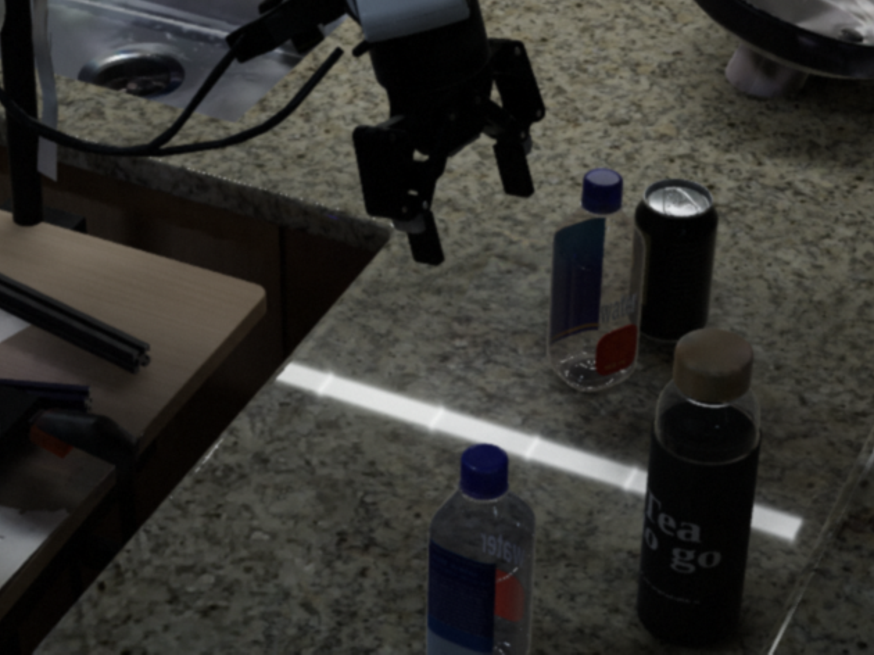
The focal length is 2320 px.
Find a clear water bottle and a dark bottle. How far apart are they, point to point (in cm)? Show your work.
Clear water bottle: pixel (593, 274), depth ≈ 173.6 cm
Dark bottle: pixel (677, 609), depth ≈ 155.7 cm
Gap in the image plane ≈ 22.8 cm
Depth gap = 173.6 - 155.7 = 17.9 cm
Distance = √(gap in the image plane² + depth gap²) = √(22.8² + 17.9²) = 29.0 cm
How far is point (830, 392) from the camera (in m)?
1.816
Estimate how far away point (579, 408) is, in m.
1.793
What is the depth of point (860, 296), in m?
1.923
